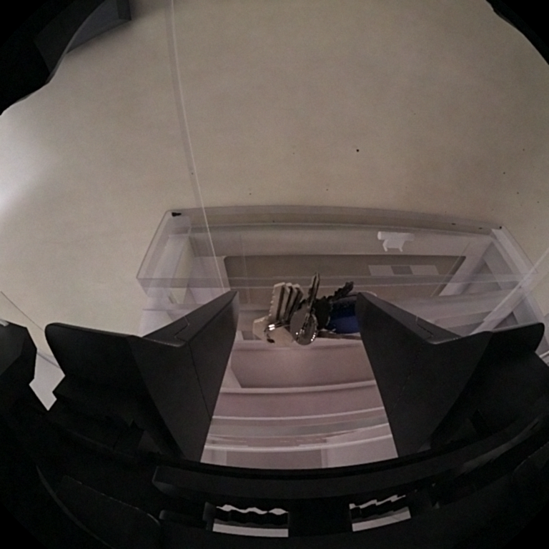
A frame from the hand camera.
**How far away does the spot at (78, 432) sit from the point where this was shot? I need it in cm. Digits only.**
3.3

**From this vantage point, how far off is the spot at (220, 382)? I need it in cm. Digits only.**
8.4

**the camera and the spot at (337, 324) less than 20 centimeters apart? (yes/no)**
Yes

**From where this photo was taken, how far away is the spot at (276, 338)? I need it in cm. Digits only.**
13.5

**Checking: how far is the spot at (276, 338) from the spot at (220, 382)? I need it in cm. Digits only.**
5.5

**Compute the depth of the spot at (189, 368) in camera coordinates. I need it in cm. Digits only.**
6.0

**How far apart are the spot at (194, 324) and the spot at (78, 432) in real space, point to point? I need it in cm. Digits only.**
4.6

**Please tell me the depth of the spot at (145, 337) as seen from the camera. I need it in cm. Digits only.**
6.0

